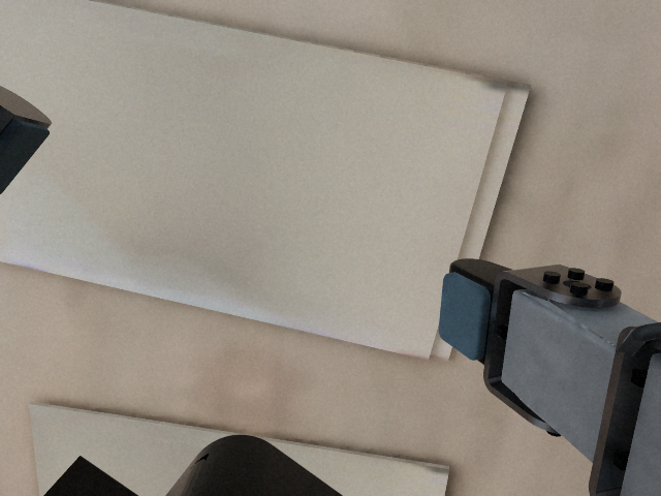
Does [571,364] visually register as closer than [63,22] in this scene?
Yes

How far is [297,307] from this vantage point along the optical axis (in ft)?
1.088

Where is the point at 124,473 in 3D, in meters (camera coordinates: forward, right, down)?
(0.387, -0.158, 0.173)

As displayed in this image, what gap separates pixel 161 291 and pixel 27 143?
223 millimetres

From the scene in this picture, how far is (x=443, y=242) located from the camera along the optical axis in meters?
0.306

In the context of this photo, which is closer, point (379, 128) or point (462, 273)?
point (462, 273)

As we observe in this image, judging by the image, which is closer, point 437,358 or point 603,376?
point 603,376

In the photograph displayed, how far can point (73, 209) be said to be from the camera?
0.331 m

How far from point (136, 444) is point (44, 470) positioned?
86 mm

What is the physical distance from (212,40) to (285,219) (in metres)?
0.111

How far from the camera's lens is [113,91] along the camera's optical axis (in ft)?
0.997

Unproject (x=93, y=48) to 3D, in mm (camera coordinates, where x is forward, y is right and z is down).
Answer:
(298, -140, -118)

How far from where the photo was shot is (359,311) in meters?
0.327

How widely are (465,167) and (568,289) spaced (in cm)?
18.4

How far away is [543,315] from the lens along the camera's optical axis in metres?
0.118

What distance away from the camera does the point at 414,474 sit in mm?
354

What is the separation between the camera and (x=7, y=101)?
0.124 metres
